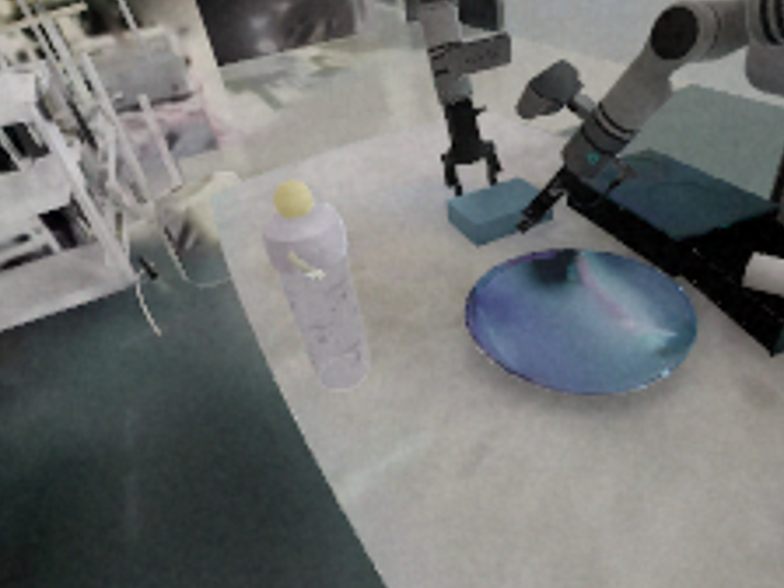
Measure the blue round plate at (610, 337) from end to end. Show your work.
True span: about 25.2 cm
Edge pixels: (465, 322), (695, 322)
Apparent span = 695 - 465 = 230 px
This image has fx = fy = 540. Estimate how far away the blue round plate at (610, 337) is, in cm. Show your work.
Depth = focal length * true span / apparent span = 540 * 25.2 / 230 = 59.2 cm
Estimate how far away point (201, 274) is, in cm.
211.1
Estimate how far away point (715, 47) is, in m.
0.52
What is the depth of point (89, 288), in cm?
217.0
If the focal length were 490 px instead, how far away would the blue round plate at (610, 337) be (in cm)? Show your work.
Depth = focal length * true span / apparent span = 490 * 25.2 / 230 = 53.7 cm
